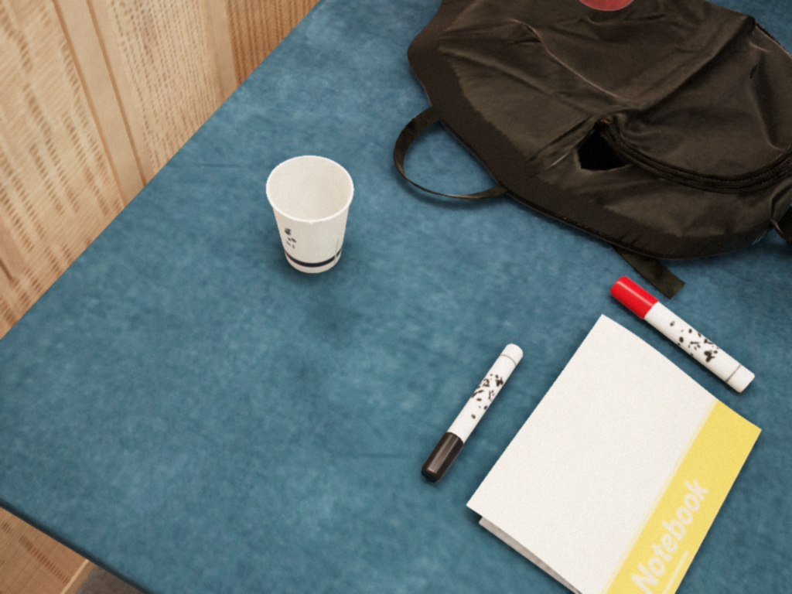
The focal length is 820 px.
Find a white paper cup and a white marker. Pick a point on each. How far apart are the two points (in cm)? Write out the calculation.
White paper cup: pixel (307, 196), depth ≈ 74.8 cm
White marker: pixel (634, 293), depth ≈ 73.4 cm
Gap in the image plane ≈ 30.8 cm
Depth gap = 74.8 − 73.4 = 1.4 cm
Distance = √(gap in the image plane² + depth gap²) = √(30.8² + 1.4²) = 30.8 cm
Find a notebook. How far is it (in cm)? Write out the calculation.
Location: (632, 469)
Opposite edges: (533, 412), (705, 535)
Span in pixels = √((705 − 533)² + (535 − 412)²) = 211 px
Actual span ≈ 16.0 cm
Depth = focal length × actual span ÷ span in pixels = 820 × 16.0 ÷ 211 = 62.2 cm
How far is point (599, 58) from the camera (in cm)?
85.4
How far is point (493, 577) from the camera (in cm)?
61.3
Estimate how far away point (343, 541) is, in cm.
62.1
